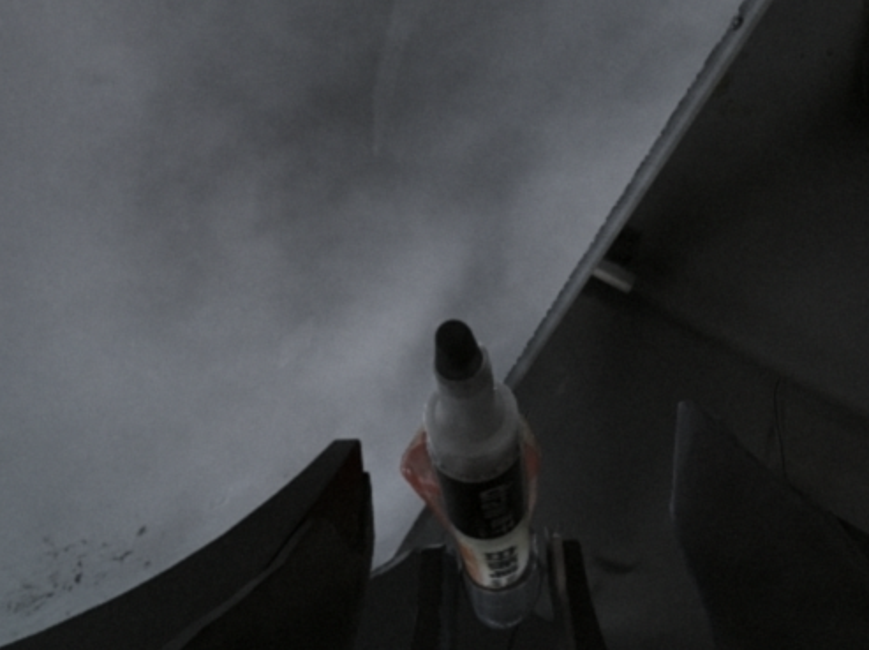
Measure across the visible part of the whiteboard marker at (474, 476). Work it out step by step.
Actual size ≈ 2.5 cm
Edges: (426, 501), (539, 443)
Apparent size = √((539 − 426)² + (501 − 443)²) = 127 px
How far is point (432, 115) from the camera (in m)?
0.18
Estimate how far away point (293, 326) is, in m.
0.22
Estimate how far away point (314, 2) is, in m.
0.14
